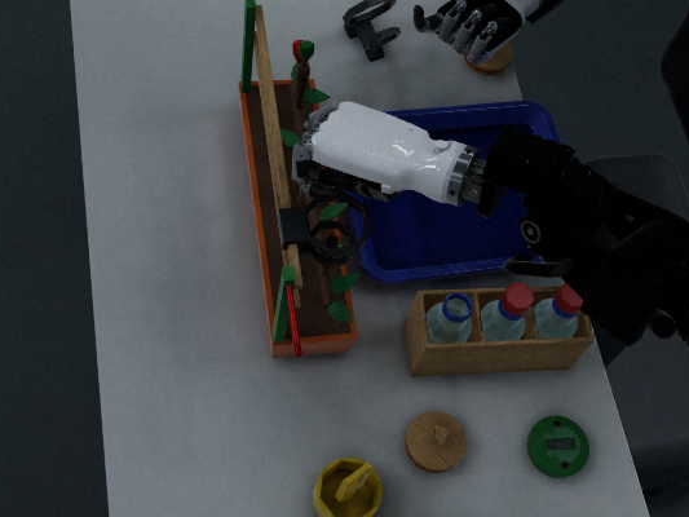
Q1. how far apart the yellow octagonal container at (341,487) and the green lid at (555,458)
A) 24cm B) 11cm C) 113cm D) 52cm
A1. A

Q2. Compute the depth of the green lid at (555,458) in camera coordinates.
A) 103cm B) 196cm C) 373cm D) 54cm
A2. A

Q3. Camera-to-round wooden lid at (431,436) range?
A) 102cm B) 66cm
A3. A

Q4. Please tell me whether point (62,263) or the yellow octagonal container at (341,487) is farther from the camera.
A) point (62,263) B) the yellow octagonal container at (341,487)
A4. A

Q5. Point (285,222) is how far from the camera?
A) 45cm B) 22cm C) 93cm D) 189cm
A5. C

